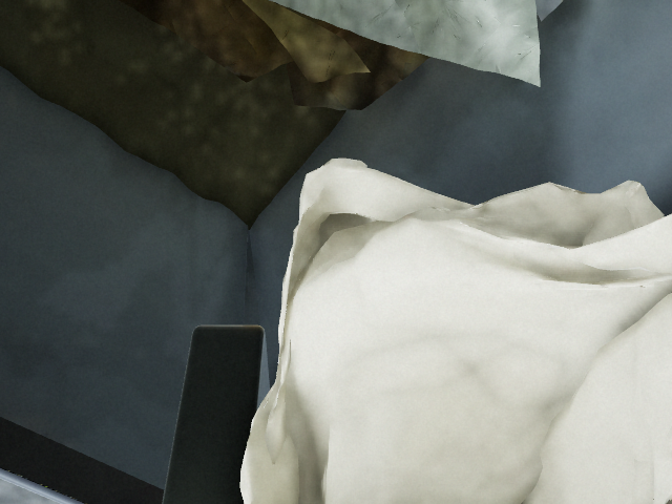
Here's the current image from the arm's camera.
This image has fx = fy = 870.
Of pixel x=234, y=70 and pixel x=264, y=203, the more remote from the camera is pixel x=264, y=203.
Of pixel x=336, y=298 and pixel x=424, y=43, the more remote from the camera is pixel x=424, y=43.
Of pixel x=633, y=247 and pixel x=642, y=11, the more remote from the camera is pixel x=642, y=11.
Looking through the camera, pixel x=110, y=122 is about 0.434 meters away.
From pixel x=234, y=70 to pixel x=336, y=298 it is 0.312 meters.
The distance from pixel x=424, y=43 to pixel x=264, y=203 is 0.189 meters.
